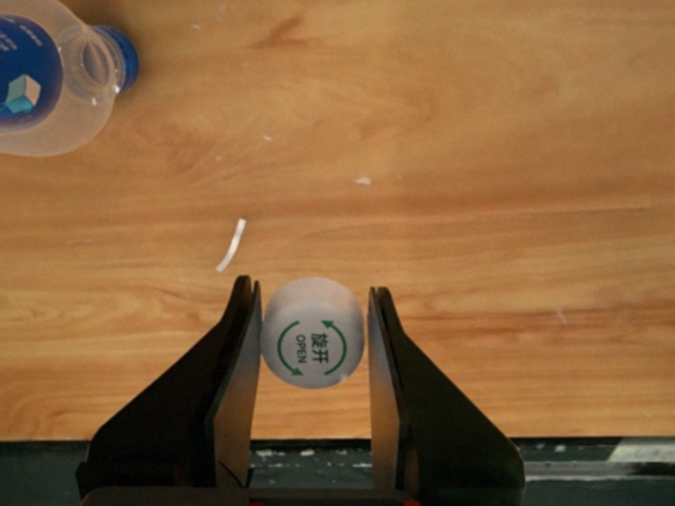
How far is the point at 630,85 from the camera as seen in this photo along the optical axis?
267mm

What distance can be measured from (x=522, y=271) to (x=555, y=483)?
119 millimetres

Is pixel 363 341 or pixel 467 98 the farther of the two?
pixel 467 98

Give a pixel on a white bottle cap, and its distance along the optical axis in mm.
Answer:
(309, 322), 186 mm

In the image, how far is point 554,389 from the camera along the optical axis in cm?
32.3

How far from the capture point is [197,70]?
29.1cm

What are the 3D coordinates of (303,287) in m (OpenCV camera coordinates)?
(-0.010, 0.010, 0.192)

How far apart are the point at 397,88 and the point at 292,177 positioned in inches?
2.42

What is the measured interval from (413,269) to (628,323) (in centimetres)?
10.0

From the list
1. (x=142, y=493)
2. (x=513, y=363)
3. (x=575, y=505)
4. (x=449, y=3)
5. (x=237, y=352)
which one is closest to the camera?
(x=142, y=493)

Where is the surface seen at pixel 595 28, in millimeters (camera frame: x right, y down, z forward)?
(101, -87, 261)

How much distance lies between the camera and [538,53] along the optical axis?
267 mm

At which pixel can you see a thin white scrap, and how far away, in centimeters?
[232, 248], 31.8 centimeters

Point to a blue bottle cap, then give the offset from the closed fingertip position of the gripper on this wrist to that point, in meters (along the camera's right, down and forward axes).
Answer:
[128, 46], offset (-0.082, -0.112, 0.084)

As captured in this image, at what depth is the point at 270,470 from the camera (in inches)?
14.42

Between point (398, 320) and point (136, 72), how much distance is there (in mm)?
183

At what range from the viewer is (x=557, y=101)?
27.3 cm

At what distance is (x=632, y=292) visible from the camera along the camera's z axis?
0.299 m

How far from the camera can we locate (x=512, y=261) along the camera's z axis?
302 millimetres

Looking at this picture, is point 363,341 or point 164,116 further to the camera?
point 164,116
